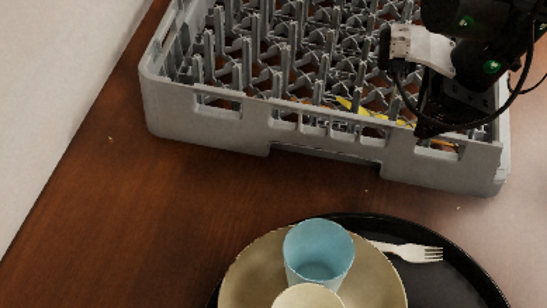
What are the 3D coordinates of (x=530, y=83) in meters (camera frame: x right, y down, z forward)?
(0.417, -0.116, 0.967)

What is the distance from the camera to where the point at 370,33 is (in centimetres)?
92.3

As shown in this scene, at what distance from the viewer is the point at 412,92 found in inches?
37.09

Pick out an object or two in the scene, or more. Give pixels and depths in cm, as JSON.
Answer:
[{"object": "grey dishwasher rack", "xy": [184, 106], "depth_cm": 81.0}, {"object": "white fork", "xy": [408, 253], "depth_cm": 74.9}, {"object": "blue cup", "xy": [314, 244], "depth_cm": 70.6}]

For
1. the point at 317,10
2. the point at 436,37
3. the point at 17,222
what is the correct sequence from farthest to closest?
1. the point at 317,10
2. the point at 17,222
3. the point at 436,37

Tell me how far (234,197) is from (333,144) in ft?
0.473

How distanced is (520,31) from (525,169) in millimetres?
346

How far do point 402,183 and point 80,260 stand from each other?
0.408 m

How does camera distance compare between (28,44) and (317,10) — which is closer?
(28,44)

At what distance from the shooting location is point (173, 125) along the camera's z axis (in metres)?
0.842

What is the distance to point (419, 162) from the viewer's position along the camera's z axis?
791 millimetres

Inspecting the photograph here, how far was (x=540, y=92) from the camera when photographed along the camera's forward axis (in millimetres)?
955

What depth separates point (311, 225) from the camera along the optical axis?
0.680m

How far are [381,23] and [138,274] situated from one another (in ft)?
1.829

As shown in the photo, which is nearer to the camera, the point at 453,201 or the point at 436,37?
the point at 436,37

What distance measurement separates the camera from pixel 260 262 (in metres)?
0.720

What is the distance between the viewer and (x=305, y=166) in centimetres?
84.2

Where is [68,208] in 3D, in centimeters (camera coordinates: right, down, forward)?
(-24.1, 6.7, 79.0)
